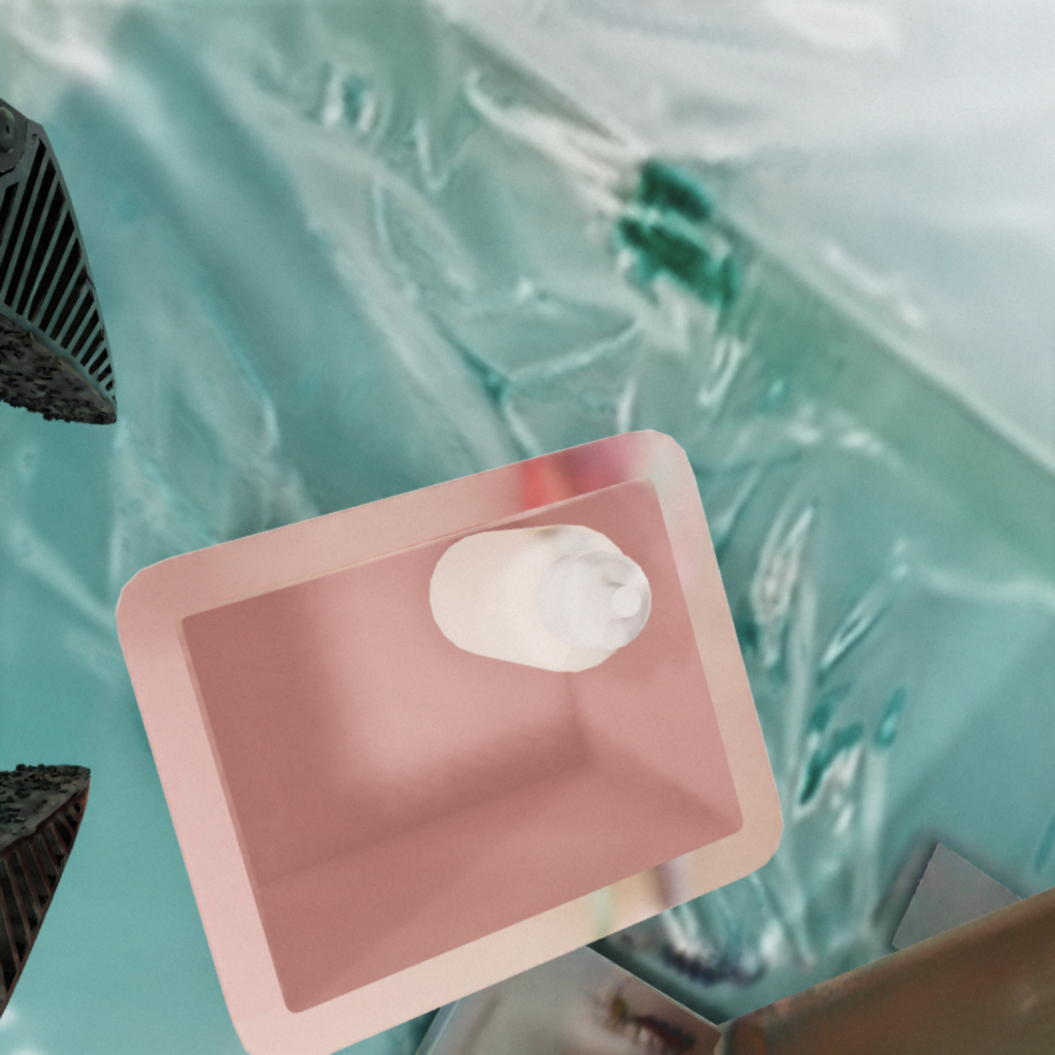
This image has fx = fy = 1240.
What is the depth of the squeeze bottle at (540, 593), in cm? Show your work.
Actual span ≈ 3.4 cm
Opposite edges: (540, 526), (540, 668)
Span in pixels = 668 − 526 = 142 px
Distance = focal length × actual span / span in pixels = 1240 × 3.4 / 142 = 29.7 cm
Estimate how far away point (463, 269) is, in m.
0.365
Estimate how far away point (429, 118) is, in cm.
36.3
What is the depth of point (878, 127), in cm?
41.6
